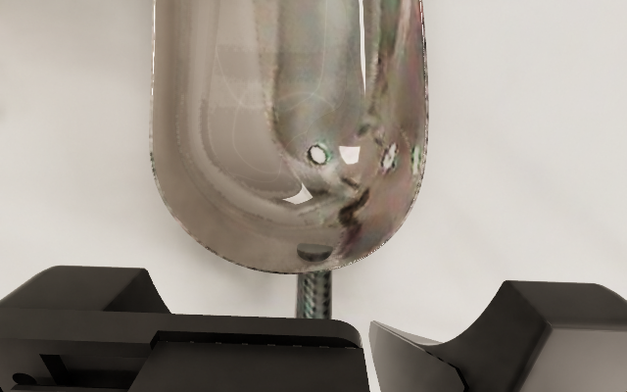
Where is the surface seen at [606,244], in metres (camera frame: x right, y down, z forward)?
(0.217, 0.036, 0.204)

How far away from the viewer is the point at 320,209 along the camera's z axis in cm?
14.6

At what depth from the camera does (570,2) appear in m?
0.13

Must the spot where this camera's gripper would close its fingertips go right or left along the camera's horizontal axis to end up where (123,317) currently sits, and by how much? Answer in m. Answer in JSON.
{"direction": "left", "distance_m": 0.029}

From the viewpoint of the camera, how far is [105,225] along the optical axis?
0.463ft

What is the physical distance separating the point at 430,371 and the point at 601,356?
4.4cm

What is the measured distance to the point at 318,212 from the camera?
0.479 ft

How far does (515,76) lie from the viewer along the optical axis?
0.462ft

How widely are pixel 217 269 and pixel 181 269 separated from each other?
0.02 metres

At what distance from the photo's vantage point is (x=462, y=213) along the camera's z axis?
0.17m

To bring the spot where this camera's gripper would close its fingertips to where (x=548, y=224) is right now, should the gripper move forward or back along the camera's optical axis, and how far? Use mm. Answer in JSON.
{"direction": "forward", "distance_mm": 34}

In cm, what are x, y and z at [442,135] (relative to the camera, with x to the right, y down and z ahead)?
(6.9, -3.2, 14.8)

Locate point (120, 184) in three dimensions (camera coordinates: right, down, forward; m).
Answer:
(-0.093, -0.005, 0.134)

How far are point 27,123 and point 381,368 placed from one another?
0.617 feet

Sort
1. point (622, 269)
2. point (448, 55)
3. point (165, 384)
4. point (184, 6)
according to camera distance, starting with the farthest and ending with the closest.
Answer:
1. point (622, 269)
2. point (448, 55)
3. point (184, 6)
4. point (165, 384)

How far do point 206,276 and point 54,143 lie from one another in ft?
0.32

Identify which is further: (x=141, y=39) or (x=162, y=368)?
(x=141, y=39)

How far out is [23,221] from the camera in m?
0.13

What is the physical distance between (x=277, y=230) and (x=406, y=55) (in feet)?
0.31

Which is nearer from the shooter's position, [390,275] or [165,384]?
[165,384]

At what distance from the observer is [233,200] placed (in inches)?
5.31

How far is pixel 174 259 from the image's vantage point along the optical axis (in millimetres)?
155

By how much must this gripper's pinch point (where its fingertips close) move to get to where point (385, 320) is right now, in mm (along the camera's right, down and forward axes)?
(52, 20, 50)

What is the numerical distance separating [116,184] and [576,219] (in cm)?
28.1

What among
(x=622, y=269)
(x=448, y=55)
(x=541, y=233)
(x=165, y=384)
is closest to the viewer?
(x=165, y=384)

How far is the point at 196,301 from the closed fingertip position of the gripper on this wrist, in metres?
0.07

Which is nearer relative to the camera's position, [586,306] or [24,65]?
[586,306]
